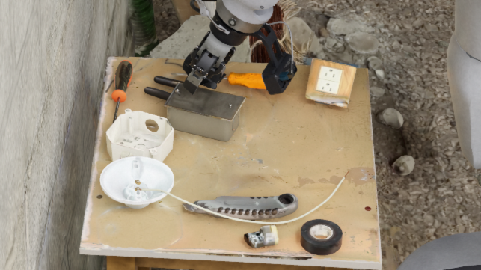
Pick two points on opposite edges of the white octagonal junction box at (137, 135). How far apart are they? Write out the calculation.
True size ≈ 10.0 cm
Opposite edges: (106, 135), (173, 136)
Size in pixels = √((173 - 106)² + (136 - 135)²) = 67 px
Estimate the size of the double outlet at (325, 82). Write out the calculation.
True size ≈ 7.0 cm
Opposite edges: (308, 78), (352, 88)
Size in pixels = √((352 - 308)² + (88 - 78)²) = 45 px
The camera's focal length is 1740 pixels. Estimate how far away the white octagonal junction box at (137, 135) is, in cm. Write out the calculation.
Distance = focal length · true size / size in pixels = 1740 · 10.0 / 67 = 259.7 cm
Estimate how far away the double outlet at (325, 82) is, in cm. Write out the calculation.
Distance = focal length · true size / size in pixels = 1740 · 7.0 / 45 = 270.7 cm
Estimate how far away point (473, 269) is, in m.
2.914
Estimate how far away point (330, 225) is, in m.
2.435
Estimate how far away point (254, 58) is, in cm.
393.9
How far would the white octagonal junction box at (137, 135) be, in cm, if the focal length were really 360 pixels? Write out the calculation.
Distance = focal length · true size / size in pixels = 360 · 10.0 / 67 = 53.7 cm
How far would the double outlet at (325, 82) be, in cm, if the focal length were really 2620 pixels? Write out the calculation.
Distance = focal length · true size / size in pixels = 2620 · 7.0 / 45 = 407.6 cm
